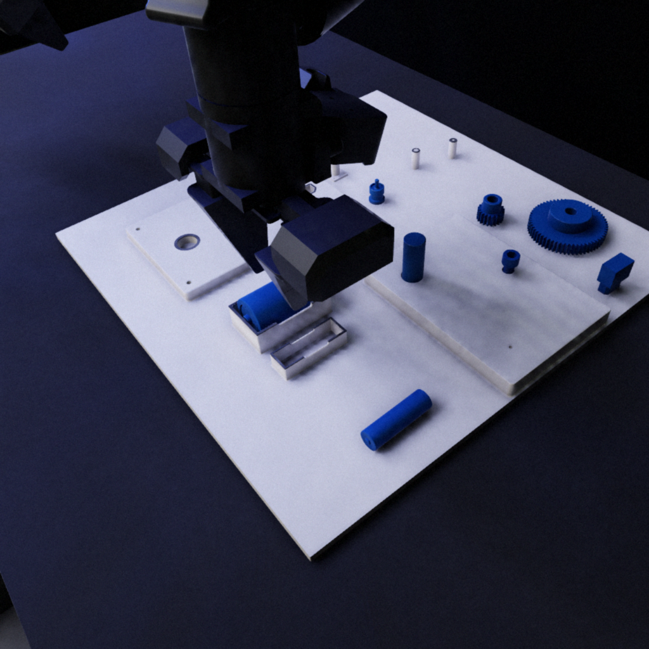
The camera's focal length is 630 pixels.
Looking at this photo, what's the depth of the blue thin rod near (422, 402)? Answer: 40.2 cm
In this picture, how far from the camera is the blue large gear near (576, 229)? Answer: 50.7 cm
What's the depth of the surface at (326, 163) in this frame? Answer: 37.5 cm
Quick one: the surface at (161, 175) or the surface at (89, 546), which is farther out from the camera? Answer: the surface at (161, 175)
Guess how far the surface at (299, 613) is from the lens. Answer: 33.8 cm
